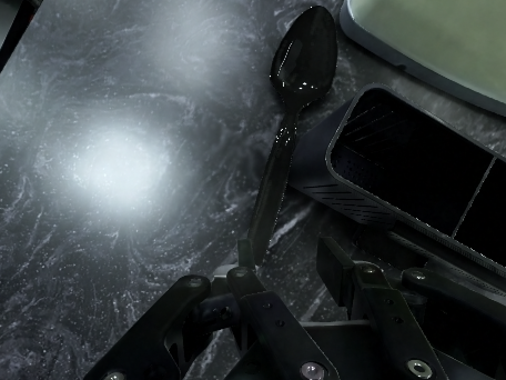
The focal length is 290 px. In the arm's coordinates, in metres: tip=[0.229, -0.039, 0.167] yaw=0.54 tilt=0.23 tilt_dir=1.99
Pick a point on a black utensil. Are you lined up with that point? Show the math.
Black utensil: pixel (306, 62)
Where the gripper would land: (257, 227)
Offset right in the picture ≈ 0.045 m
Offset up in the picture ≈ 0.148 m
Picture right, in the arm's axes = (cos(yaw), sin(yaw)) = (cos(0.54), sin(0.54)) = (0.858, 0.514)
Picture up, in the arm's axes = (-sin(yaw), cos(yaw)) = (-0.514, 0.858)
Move = offset right × picture right + offset up × picture up = 0.045 × (0.858, 0.514) + 0.148 × (-0.514, 0.858) = (-0.037, 0.150) m
Goal = tip + move = (0.229, -0.039) + (-0.037, 0.150) = (0.192, 0.111) m
Distance to move = √((-0.037)² + 0.150²) = 0.154 m
Lined up (within 0.02 m)? 0.154 ≥ 0.02, so no
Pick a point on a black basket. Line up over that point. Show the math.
Black basket: pixel (387, 160)
Where the gripper would land: (257, 227)
Offset right in the picture ≈ 0.112 m
Offset up in the picture ≈ 0.059 m
Picture right, in the arm's axes = (cos(yaw), sin(yaw)) = (cos(0.54), sin(0.54)) = (0.858, 0.514)
Picture up, in the arm's axes = (-sin(yaw), cos(yaw)) = (-0.514, 0.858)
Move = offset right × picture right + offset up × picture up = 0.112 × (0.858, 0.514) + 0.059 × (-0.514, 0.858) = (0.066, 0.108) m
Goal = tip + move = (0.229, -0.039) + (0.066, 0.108) = (0.295, 0.069) m
Distance to move = √(0.066² + 0.108²) = 0.127 m
Lined up already (within 0.02 m)? 0.127 ≥ 0.02, so no
